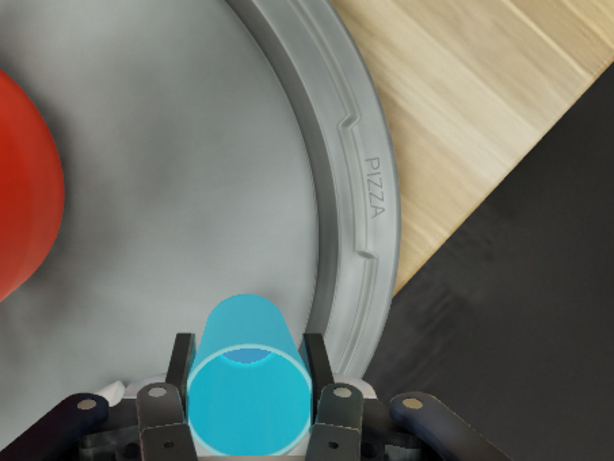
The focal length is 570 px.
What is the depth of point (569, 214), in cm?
100.0
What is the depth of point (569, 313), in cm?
105.0
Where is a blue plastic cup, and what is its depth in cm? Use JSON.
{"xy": [244, 407], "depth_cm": 20.5}
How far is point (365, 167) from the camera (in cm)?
22.1
